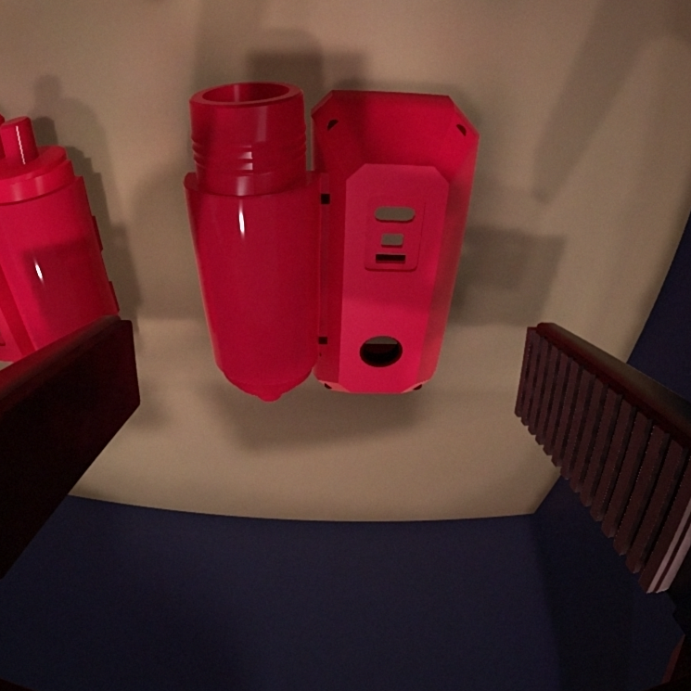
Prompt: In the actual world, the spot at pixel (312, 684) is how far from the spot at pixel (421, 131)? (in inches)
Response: 8.4 inches

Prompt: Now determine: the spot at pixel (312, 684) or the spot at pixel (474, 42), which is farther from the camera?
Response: The spot at pixel (312, 684)

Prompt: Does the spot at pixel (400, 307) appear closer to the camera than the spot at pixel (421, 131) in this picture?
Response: No

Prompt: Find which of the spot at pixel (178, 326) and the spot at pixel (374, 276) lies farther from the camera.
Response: The spot at pixel (178, 326)

